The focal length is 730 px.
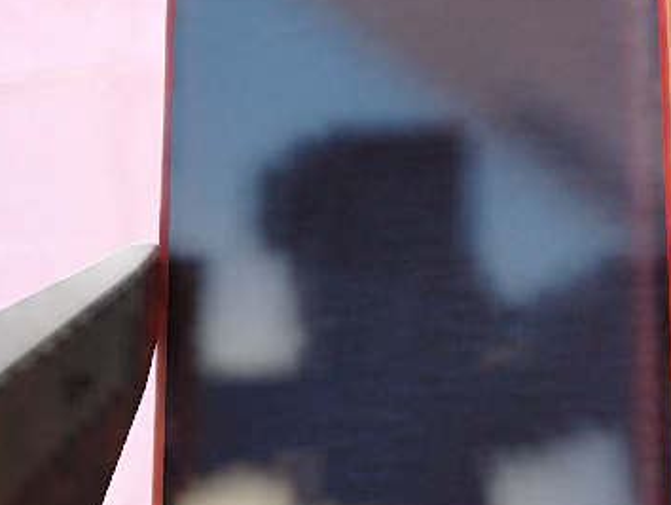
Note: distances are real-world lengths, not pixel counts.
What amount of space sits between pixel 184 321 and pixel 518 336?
0.159 feet

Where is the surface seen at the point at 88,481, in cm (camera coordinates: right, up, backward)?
(-2.9, -2.6, -8.9)

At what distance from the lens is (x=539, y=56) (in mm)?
105

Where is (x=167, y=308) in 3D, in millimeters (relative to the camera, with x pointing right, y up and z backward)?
(-25, -8, -109)

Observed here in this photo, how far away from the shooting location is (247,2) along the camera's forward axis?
0.347 ft

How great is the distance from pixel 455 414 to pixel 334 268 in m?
0.027

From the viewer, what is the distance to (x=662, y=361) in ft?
0.353

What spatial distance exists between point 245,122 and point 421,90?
1.05 inches

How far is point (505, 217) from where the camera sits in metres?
0.107

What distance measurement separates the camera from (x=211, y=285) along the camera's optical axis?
0.109 m

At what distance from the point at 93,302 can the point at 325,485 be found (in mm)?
45

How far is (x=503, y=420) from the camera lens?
10.9 centimetres

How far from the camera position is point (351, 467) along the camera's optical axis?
0.360 feet

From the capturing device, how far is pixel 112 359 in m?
0.093
